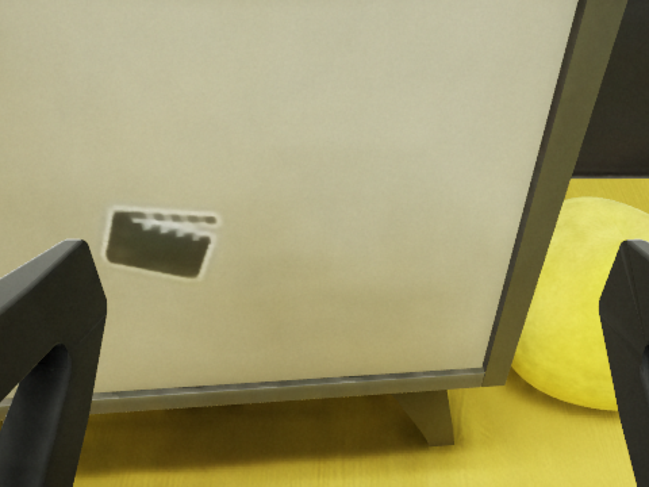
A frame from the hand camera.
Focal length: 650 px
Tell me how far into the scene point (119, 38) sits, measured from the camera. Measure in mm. Close to 227 mm.
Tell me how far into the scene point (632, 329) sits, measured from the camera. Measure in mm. Close to 88 mm.
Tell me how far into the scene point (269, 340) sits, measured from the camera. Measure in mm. Close to 356 mm.
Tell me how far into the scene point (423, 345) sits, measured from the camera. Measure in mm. Close to 368 mm.
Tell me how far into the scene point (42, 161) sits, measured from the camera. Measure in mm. Close to 263 mm.
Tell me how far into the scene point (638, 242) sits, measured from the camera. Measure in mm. Close to 88 mm.
